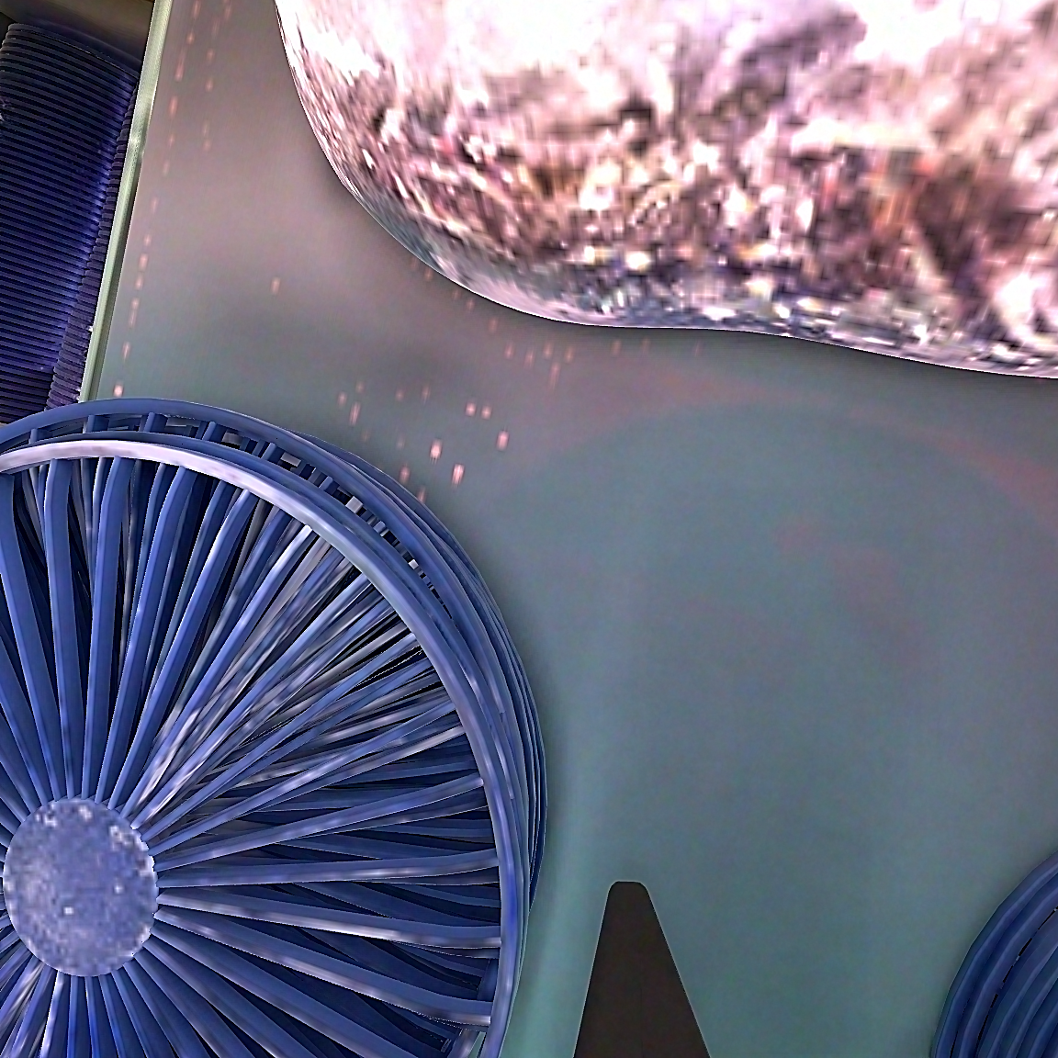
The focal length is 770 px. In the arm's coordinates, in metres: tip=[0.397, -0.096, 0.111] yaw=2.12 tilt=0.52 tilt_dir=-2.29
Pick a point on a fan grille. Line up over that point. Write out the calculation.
Fan grille: at (95, 416)
Going straight down, the gripper lands at: (652, 786)
Error right in the picture ≈ -0.098 m
Error up in the picture ≈ 0.075 m
Picture right, in the arm's axes = (cos(yaw), sin(yaw)) = (cos(2.12), sin(2.12)) = (-0.522, 0.853)
Picture up, in the arm's axes = (-sin(yaw), cos(yaw)) = (-0.853, -0.522)
Move = error right * picture right + error up * picture up = -0.098 * (-0.522, 0.853) + 0.075 * (-0.853, -0.522) = (-0.013, -0.123) m
Goal = tip + move = (0.397, -0.096) + (-0.013, -0.123) = (0.384, -0.219) m
Length of the move = sqrt((-0.013)^2 + (-0.123)^2) = 0.124 m
Lined up to begin with (within 0.02 m)? 0.124 >= 0.02, so no
